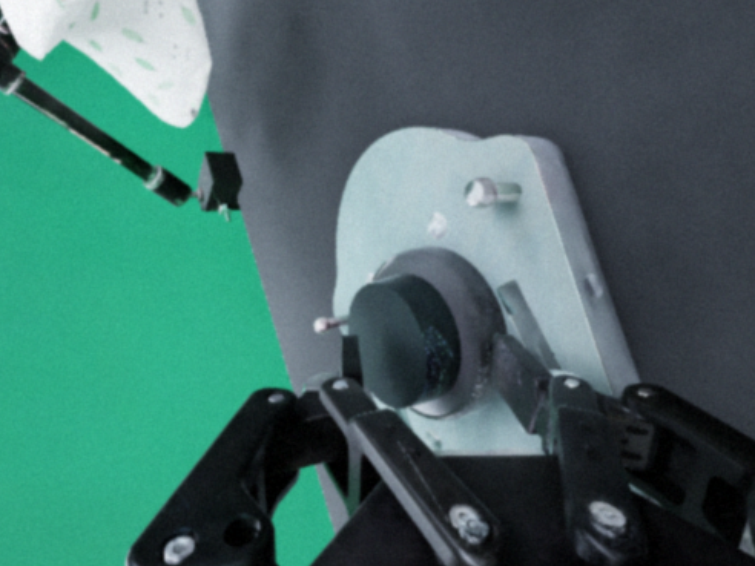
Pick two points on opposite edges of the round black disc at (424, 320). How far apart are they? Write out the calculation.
Physical span ~ 8.3 cm
Endpoints: (403, 251), (455, 419)
Span in the image = sqrt((455 - 403)**2 + (419 - 251)**2) = 176 px
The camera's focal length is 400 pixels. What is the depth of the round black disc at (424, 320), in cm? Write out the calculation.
Distance from the camera = focal length * physical span / span in the image = 400 * 8.3 / 176 = 18.9 cm
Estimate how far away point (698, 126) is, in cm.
13.2
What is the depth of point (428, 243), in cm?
21.0
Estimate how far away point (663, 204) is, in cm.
14.2
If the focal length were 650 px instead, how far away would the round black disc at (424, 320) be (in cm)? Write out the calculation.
Distance from the camera = focal length * physical span / span in the image = 650 * 8.3 / 176 = 30.7 cm
